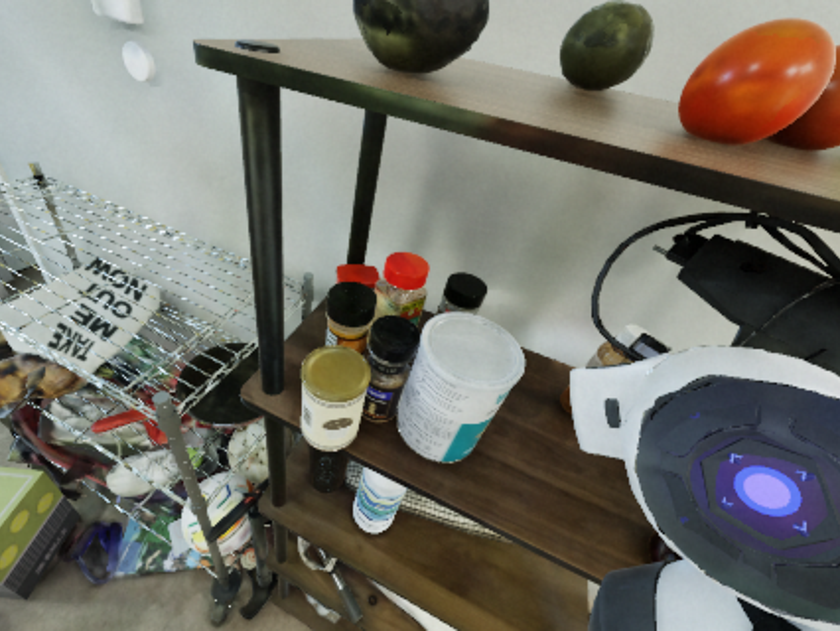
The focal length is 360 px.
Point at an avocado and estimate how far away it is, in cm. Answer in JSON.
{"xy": [628, 28], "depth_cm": 27.9}
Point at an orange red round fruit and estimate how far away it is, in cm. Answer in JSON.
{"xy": [766, 68], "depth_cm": 17.3}
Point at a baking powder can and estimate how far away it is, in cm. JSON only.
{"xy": [346, 417], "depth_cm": 37.0}
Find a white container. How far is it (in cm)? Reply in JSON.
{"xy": [438, 420], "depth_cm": 37.1}
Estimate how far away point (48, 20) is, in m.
0.767
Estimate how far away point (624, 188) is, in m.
0.509
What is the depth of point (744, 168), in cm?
16.6
